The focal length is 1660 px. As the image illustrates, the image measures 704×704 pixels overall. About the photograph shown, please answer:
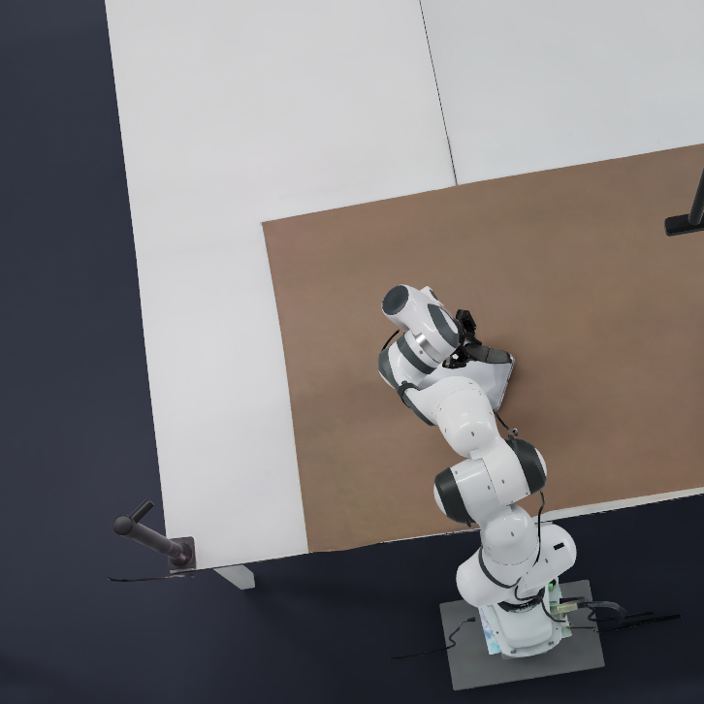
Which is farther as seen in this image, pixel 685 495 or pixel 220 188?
pixel 220 188

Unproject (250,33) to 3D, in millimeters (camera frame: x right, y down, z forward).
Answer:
(-250, -784, 4087)

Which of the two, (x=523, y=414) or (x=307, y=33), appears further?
(x=307, y=33)

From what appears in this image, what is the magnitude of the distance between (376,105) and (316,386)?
2.329ft

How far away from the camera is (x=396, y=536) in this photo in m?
3.719

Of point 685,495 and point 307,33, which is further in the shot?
point 307,33

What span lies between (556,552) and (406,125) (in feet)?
3.788

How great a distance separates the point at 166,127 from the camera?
4.045 meters

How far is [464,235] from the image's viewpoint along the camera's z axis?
388.5cm

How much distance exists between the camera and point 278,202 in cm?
396.7

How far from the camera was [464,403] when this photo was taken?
3.172 m

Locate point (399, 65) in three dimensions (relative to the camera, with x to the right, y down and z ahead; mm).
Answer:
(114, -693, 4015)

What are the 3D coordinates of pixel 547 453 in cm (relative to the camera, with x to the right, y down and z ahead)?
(44.0, 22.8, 373.4)

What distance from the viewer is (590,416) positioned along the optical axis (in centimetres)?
374.6

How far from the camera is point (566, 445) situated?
3.735 meters

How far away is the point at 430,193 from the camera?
12.866 ft

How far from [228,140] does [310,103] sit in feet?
0.718

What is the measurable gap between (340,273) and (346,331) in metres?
0.141

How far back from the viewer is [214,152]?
13.174ft

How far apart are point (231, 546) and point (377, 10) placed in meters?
1.355

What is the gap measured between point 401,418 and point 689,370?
0.661 meters
